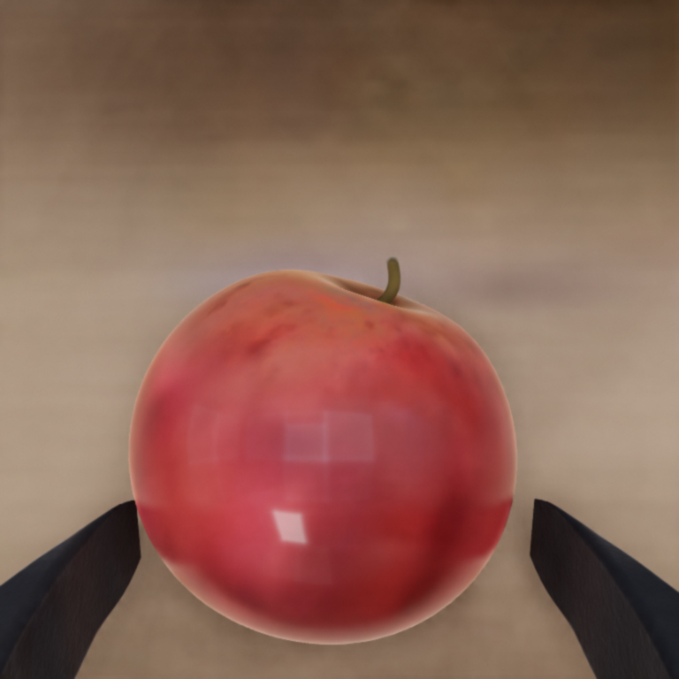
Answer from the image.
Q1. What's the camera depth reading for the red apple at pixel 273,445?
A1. roughly 5.2 inches

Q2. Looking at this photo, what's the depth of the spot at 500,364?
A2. roughly 8.5 inches

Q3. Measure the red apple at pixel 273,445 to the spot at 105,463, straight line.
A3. roughly 3.7 inches

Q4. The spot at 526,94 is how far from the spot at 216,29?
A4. roughly 3.5 inches

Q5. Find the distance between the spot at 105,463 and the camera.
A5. roughly 8.4 inches

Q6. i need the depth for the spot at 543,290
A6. roughly 8.6 inches

